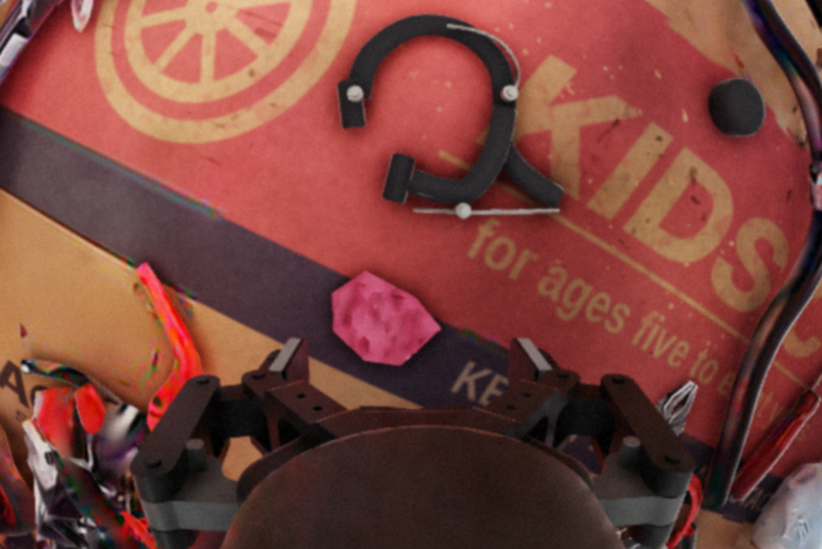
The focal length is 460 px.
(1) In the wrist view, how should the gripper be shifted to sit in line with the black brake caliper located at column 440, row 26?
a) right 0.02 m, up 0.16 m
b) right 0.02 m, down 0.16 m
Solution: a
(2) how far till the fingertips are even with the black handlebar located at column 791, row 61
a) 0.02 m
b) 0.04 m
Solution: a
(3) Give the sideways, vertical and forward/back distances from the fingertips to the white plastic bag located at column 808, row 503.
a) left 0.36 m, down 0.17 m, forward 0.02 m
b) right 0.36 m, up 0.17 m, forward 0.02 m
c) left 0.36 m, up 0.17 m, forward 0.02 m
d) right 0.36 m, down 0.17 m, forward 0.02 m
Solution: d
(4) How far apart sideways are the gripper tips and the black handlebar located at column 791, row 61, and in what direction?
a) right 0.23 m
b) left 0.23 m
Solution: a
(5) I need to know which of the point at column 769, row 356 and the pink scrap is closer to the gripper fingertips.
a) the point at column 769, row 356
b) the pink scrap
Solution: b
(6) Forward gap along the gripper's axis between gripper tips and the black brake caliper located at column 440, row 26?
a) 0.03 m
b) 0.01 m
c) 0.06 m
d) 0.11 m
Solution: c
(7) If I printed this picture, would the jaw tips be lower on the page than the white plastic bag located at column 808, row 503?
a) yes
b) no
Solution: b
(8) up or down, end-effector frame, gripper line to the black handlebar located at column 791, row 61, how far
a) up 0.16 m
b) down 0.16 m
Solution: a
